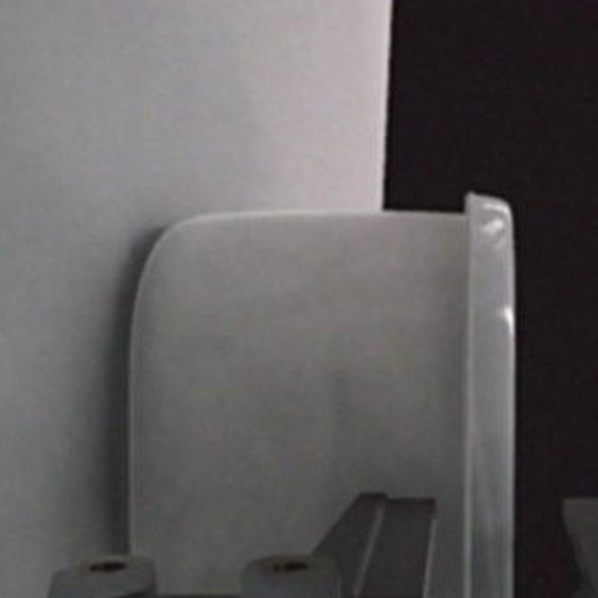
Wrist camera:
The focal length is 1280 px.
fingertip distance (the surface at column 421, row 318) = 0.041 metres
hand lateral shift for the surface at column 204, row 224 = 0.050 metres left
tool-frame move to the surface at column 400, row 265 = 0.016 metres left, 0.047 metres up and 0.011 metres forward
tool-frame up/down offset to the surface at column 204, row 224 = 0.053 metres up
